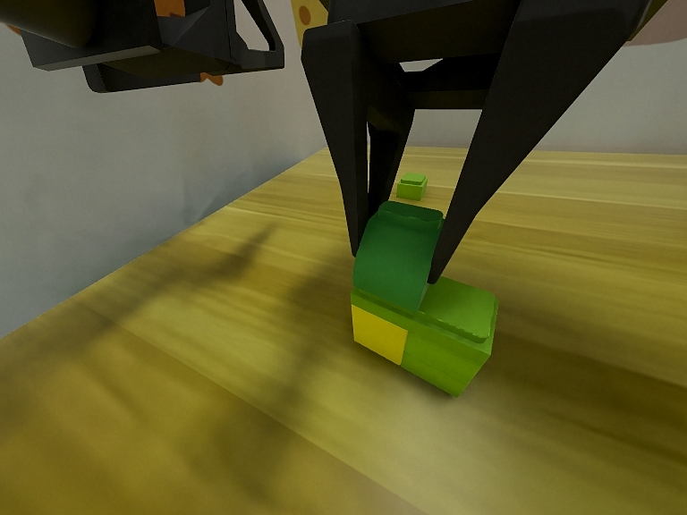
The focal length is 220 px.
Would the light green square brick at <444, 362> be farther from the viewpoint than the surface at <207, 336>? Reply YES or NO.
NO
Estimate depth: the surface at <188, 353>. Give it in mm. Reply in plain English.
Depth: 145 mm.
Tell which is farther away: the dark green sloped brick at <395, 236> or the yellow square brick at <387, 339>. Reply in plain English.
The yellow square brick, by depth.
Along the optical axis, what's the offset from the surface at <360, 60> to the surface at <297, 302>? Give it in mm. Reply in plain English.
105 mm farther.
